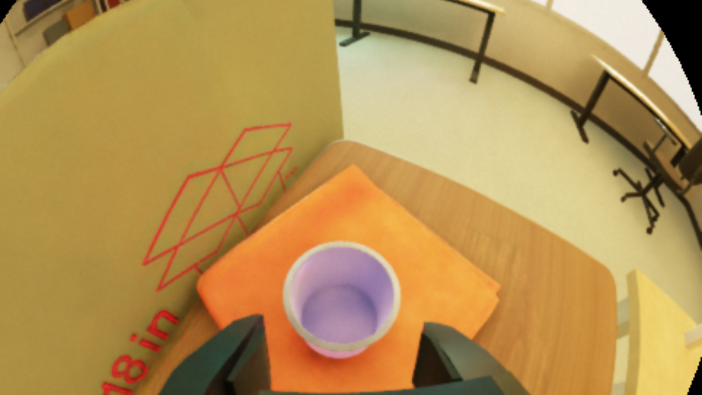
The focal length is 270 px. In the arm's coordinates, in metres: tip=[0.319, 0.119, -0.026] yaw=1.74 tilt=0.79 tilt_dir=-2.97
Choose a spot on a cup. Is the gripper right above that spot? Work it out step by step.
Cup: pixel (332, 283)
Going straight down, the gripper lands at: (343, 351)
Offset right in the picture ~ -0.003 m
Offset up in the picture ~ 0.046 m
Picture right, in the arm's axes = (cos(yaw), sin(yaw)) = (cos(1.74), sin(1.74)) = (-0.168, 0.986)
Picture up, in the arm's axes = (-sin(yaw), cos(yaw)) = (-0.986, -0.168)
Move = offset right * picture right + offset up * picture up = -0.003 * (-0.168, 0.986) + 0.046 * (-0.986, -0.168) = (-0.045, -0.011) m
New position = tip + move = (0.319, 0.119) + (-0.045, -0.011) = (0.274, 0.108) m
Length of the move = sqrt((-0.045)**2 + (-0.011)**2) = 0.046 m
Lined up (within 0.02 m)? 0.046 >= 0.02, so no
